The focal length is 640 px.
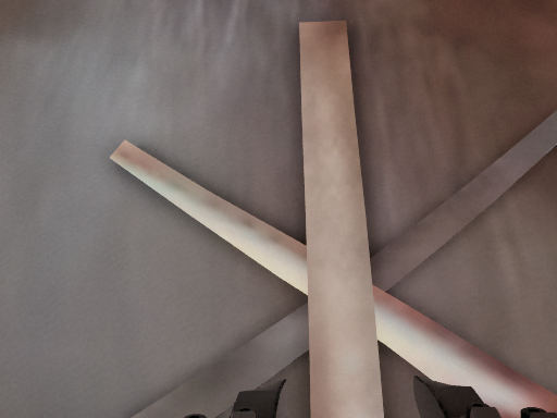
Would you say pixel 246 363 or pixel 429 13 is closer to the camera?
pixel 246 363

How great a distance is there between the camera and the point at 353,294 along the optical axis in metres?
0.276

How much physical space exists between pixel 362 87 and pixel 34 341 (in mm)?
201

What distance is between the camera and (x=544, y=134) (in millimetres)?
310

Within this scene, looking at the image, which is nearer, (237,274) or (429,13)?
(237,274)

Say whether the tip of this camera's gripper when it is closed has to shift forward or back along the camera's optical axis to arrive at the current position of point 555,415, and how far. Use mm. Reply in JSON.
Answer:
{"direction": "back", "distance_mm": 85}

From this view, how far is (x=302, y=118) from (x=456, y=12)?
0.111 m

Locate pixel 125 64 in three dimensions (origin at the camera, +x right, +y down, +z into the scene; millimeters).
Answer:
(-84, -80, 356)

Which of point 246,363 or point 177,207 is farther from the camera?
point 177,207

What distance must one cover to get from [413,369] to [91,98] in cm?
21.6

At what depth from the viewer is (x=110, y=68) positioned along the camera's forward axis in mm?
356

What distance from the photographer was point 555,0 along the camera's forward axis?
351 millimetres

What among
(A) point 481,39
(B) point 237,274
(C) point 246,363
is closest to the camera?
(C) point 246,363

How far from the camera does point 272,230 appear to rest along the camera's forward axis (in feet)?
0.968

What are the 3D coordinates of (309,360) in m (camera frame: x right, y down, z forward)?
(0.013, 0.064, 0.270)

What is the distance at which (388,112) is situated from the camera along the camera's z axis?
325 millimetres

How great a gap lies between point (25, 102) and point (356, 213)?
191mm

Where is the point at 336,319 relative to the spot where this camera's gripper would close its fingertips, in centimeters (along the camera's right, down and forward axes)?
(-0.1, -1.8, 3.9)

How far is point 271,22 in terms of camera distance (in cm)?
36.1

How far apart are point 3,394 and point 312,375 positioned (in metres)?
0.133

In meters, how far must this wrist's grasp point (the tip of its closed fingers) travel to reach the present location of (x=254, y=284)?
0.074

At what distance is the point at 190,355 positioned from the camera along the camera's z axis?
276 millimetres

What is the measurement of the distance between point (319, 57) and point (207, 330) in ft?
0.501

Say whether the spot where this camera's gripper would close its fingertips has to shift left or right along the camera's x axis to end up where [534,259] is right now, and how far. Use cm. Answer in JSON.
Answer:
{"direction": "right", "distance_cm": 8.6}

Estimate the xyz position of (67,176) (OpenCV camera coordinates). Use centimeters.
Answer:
(-10.6, -1.6, 32.4)

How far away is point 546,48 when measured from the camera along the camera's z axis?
0.336 meters

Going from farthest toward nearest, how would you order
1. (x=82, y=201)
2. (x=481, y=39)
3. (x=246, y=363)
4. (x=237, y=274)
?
(x=481, y=39) → (x=82, y=201) → (x=237, y=274) → (x=246, y=363)
